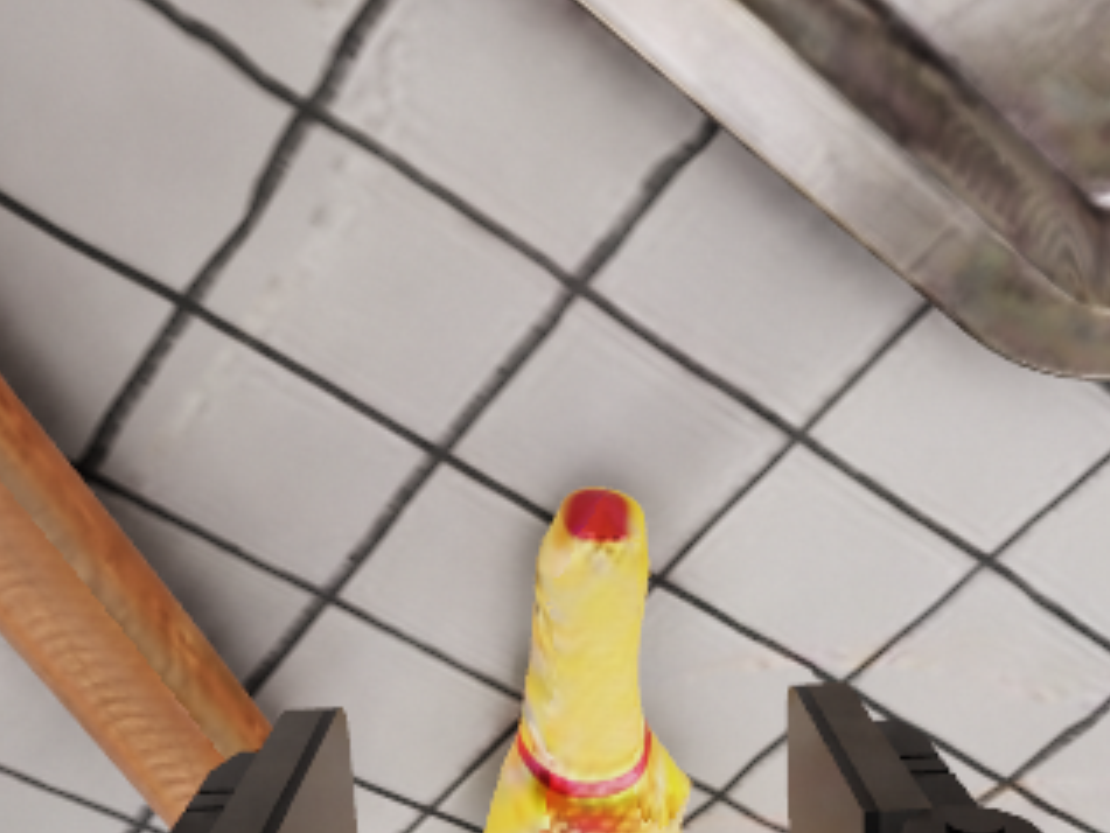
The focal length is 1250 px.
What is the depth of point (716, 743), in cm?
25.5
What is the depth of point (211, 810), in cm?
13.2
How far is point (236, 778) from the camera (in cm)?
13.9
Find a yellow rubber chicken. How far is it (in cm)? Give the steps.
Location: (597, 785)
Endpoints: (500, 771), (681, 771)
Size in the image = 681 - 500 = 181 px
Real size ~ 3.5 cm
Distance from the camera = focal length * real size / size in the image = 1250 * 3.5 / 181 = 24.2 cm
